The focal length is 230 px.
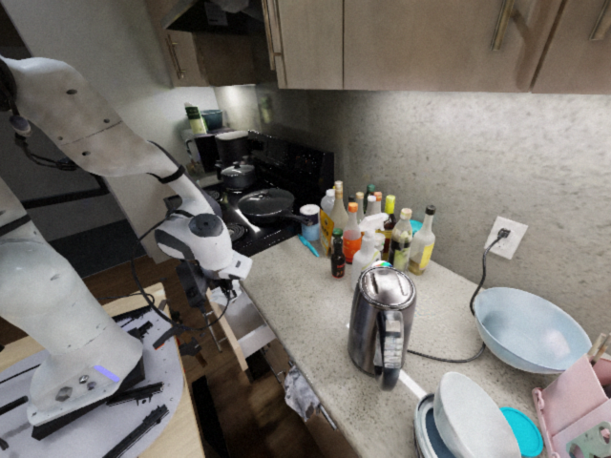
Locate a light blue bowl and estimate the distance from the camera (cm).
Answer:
(507, 329), 61.2 cm

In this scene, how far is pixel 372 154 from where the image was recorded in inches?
35.77

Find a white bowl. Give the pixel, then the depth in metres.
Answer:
[481, 427], 0.413 metres

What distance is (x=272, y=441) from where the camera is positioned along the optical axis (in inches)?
45.45

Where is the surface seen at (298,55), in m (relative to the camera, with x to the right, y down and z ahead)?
(-0.012, -0.464, 0.630)

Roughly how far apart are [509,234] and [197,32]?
1562 millimetres

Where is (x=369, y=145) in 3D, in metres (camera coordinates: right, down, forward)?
(0.262, -0.328, 0.904)

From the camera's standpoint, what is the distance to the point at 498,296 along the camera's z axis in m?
0.624

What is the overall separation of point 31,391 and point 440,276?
1.116 m

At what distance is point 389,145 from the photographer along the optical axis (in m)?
0.833

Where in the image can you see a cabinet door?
(319, 60)

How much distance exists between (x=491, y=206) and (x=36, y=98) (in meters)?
0.967

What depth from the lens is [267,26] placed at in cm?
63.7

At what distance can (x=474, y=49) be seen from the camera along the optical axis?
0.322 meters

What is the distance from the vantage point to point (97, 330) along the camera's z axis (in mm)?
570

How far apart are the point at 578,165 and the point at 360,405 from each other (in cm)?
70.5

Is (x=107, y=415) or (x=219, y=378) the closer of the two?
(x=107, y=415)

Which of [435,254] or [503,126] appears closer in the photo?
[503,126]

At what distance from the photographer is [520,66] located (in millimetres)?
289

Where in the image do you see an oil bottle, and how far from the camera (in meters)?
(422,247), 0.738 meters

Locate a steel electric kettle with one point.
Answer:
(380, 294)

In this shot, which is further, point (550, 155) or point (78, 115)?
point (550, 155)
